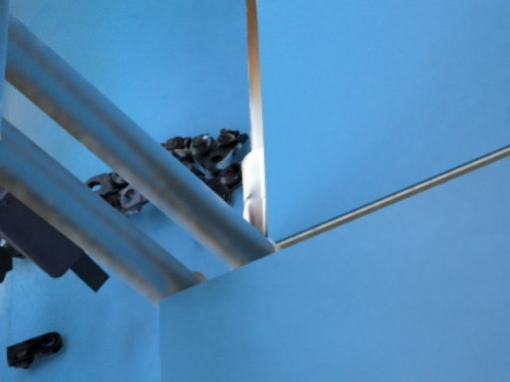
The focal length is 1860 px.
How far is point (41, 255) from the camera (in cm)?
123.9
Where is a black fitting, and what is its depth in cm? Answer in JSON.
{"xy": [17, 354], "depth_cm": 141.5}
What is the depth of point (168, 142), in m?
1.435
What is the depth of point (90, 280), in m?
1.338
